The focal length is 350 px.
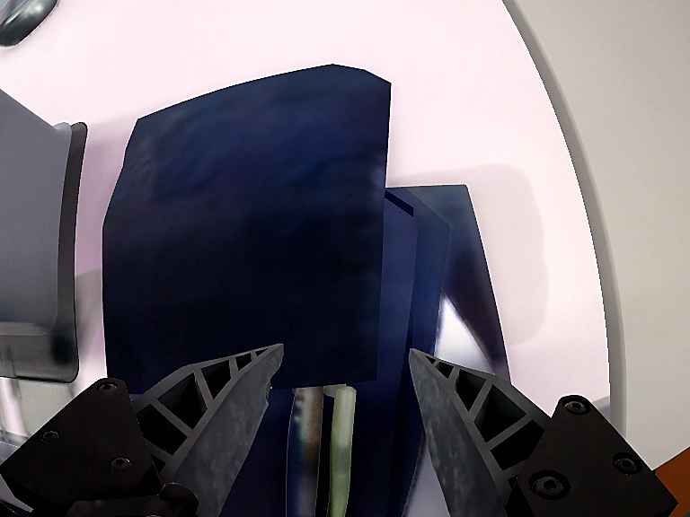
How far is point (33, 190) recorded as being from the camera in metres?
0.155

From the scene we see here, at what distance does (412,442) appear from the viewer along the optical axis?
15.1 cm

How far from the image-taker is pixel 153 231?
0.161m

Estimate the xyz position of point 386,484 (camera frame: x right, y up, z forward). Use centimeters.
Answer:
(1.9, -10.5, 14.1)

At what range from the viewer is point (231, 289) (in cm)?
15.4

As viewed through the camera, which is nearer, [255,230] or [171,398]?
[171,398]

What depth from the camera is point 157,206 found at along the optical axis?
165mm

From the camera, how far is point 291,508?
0.131 meters

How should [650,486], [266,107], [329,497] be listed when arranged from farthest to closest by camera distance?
[266,107], [329,497], [650,486]

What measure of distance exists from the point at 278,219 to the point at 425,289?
7.6 cm

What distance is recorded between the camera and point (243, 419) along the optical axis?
0.077m

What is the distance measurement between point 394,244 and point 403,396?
0.231 feet

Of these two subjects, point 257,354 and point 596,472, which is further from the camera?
point 257,354

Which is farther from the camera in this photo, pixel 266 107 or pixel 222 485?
pixel 266 107

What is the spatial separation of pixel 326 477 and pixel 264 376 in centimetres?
8.4

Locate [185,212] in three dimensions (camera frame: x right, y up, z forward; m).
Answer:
(-0.079, 0.023, 0.161)

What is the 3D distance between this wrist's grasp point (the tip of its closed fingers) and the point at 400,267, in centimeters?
5.5

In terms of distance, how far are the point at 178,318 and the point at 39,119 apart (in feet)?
0.561

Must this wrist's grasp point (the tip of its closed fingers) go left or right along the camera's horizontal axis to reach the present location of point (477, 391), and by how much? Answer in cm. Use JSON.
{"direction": "right", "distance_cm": 3.3}

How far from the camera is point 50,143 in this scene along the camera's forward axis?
16.9 centimetres

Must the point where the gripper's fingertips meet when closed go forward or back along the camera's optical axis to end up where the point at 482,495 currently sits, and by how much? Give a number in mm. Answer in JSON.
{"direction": "back", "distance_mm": 68}

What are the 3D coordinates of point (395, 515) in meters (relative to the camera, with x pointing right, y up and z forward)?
(0.025, -0.129, 0.143)

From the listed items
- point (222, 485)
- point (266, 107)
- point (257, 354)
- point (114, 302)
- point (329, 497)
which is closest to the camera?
point (222, 485)

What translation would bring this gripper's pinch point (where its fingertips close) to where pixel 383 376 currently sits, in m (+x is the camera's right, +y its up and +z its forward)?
(0.016, -0.020, 0.033)

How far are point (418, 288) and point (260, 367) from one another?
94 mm

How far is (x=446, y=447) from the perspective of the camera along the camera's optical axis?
69 millimetres

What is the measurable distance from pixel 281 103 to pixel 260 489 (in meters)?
0.204
